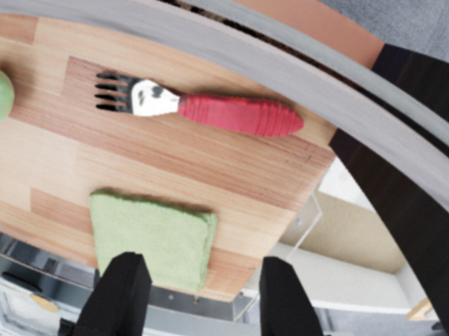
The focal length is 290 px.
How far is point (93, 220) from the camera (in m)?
0.22
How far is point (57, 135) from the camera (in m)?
0.19
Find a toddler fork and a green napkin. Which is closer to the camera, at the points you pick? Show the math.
Toddler fork: pixel (239, 120), depth ≈ 17.1 cm
Green napkin: pixel (174, 231), depth ≈ 22.4 cm
Comparison: 17.1 < 22.4
Closer: toddler fork
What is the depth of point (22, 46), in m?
0.15
